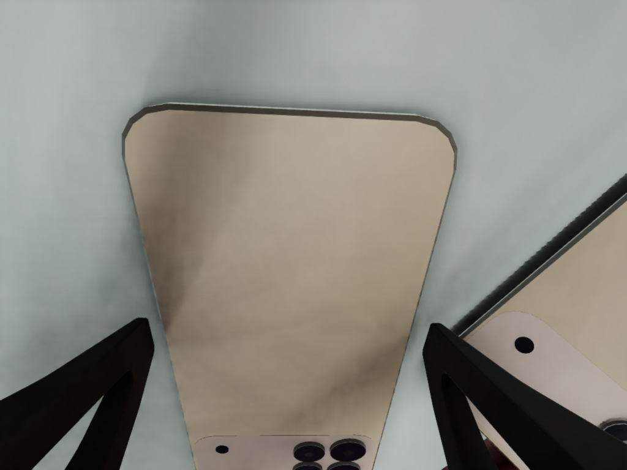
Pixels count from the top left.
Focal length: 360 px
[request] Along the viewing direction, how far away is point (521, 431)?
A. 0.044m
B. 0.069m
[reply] B
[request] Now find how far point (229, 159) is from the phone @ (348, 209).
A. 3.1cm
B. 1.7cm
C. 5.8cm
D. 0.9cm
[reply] A
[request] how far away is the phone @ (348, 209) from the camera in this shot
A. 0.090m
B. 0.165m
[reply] A
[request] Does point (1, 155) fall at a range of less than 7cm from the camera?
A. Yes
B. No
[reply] B
